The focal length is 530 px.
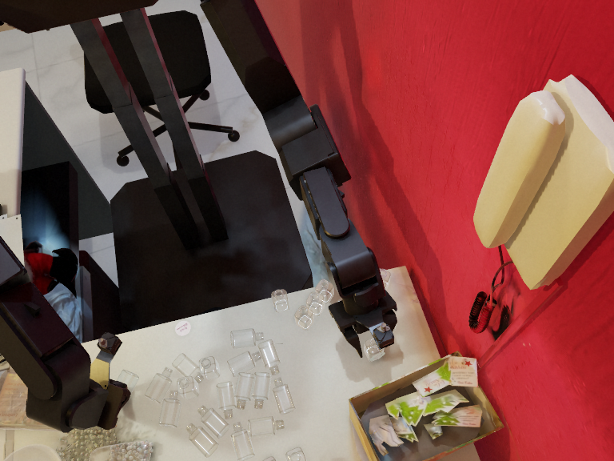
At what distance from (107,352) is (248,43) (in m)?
0.558

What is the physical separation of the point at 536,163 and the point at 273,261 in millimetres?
1308

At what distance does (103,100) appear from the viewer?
179.8cm

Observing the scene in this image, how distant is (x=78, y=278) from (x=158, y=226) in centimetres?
37.2

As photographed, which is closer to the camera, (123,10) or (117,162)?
(123,10)

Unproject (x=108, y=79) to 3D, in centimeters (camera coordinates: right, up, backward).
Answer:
(-41.9, 31.8, -110.8)

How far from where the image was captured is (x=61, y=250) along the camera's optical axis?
149.2cm

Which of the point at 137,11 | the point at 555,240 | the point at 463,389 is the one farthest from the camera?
the point at 137,11

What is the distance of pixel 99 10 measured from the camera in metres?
0.842

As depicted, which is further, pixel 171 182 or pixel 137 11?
pixel 171 182

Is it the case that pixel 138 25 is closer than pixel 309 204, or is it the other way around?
pixel 309 204

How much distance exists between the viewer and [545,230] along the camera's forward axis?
1.566 ft

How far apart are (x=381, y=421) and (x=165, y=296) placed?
1.019m

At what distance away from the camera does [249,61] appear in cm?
90.3

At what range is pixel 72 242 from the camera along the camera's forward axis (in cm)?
156.0

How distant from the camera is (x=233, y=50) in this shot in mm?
897

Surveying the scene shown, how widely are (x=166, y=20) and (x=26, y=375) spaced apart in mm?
1628

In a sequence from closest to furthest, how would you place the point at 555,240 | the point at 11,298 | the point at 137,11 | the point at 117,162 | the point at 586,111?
the point at 586,111, the point at 555,240, the point at 11,298, the point at 137,11, the point at 117,162

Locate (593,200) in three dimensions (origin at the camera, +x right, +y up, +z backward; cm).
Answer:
(21.8, 2.3, -40.1)

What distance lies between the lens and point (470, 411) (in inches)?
31.27

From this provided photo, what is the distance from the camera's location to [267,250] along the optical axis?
1.716 meters

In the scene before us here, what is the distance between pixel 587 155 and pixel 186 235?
1.402 m

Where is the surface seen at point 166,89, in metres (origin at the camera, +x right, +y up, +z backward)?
(-0.312, 0.314, -1.171)
